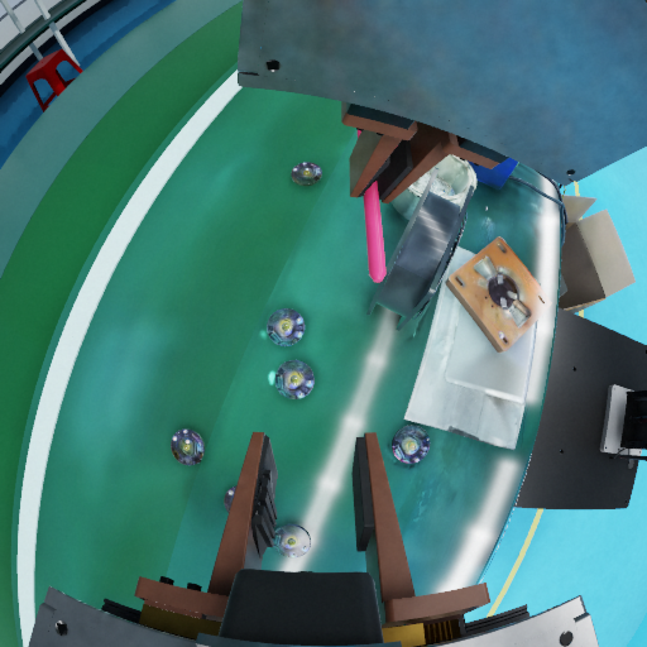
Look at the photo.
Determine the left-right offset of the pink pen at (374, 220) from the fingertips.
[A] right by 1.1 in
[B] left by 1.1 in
A
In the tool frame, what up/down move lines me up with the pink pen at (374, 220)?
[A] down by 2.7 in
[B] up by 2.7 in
B
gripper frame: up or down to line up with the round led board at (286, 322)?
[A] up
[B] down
B
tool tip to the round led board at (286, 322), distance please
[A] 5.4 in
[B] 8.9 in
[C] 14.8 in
B
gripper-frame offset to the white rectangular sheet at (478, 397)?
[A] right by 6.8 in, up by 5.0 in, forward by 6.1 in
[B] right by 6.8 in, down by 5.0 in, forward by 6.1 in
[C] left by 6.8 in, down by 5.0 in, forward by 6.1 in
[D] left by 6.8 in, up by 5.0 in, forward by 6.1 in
B
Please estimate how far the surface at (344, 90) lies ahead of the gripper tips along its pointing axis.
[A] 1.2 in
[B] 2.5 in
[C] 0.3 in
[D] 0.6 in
A
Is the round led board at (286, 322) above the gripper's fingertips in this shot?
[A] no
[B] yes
B
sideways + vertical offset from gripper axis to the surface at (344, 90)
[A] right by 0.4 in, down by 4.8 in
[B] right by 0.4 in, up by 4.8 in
B
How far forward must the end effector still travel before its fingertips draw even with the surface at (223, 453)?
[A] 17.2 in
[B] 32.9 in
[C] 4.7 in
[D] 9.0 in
C
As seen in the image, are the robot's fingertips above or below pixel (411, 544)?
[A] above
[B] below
A
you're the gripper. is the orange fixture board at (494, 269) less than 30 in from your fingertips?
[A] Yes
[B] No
A
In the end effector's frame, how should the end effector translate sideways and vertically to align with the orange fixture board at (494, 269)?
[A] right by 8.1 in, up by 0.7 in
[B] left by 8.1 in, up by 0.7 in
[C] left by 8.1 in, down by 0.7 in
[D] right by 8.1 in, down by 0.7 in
D
